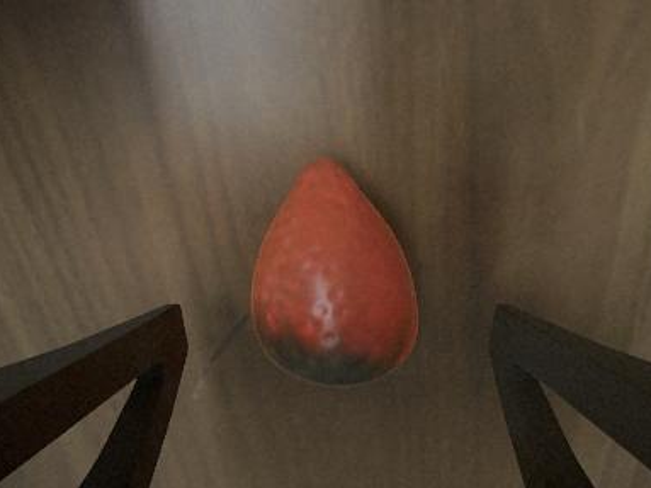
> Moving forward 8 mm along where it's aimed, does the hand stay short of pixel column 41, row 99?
Yes.
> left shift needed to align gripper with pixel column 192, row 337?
Yes.
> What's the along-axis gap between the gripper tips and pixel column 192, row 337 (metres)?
0.017 m.
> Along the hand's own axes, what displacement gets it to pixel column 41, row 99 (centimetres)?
Left 6.9 cm, up 5.1 cm, forward 1.9 cm.
